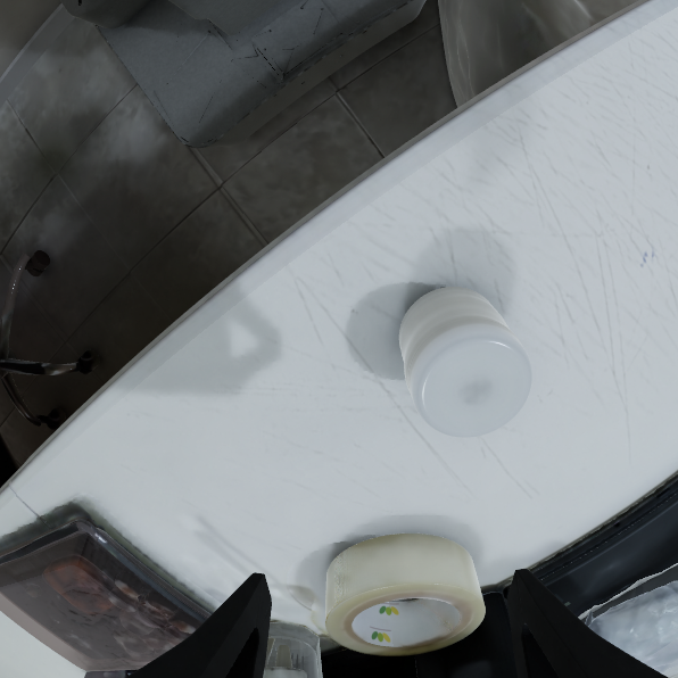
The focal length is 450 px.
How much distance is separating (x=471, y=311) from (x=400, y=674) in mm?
418

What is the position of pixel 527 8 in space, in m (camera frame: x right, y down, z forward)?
(0.205, -0.371, 0.378)

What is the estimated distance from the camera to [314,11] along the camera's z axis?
0.552m

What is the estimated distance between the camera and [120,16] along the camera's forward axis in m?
0.526

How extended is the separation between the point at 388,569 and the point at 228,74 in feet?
2.214

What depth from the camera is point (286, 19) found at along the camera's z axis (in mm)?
559

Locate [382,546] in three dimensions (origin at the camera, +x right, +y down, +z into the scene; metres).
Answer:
(0.027, 0.142, 0.285)

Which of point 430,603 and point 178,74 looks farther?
point 178,74

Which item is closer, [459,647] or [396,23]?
[459,647]

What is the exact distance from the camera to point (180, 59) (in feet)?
1.923

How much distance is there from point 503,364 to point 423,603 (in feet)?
0.845

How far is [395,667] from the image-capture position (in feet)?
1.236

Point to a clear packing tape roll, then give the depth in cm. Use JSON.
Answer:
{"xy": [355, 578], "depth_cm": 27.1}

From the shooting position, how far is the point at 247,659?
0.307 feet

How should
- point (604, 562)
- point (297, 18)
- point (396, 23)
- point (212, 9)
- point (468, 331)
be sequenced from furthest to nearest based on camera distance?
point (396, 23) > point (297, 18) > point (212, 9) > point (604, 562) > point (468, 331)

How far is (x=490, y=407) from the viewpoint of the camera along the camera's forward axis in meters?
0.182

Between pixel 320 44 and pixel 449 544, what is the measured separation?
660 mm

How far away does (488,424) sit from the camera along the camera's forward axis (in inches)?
7.32
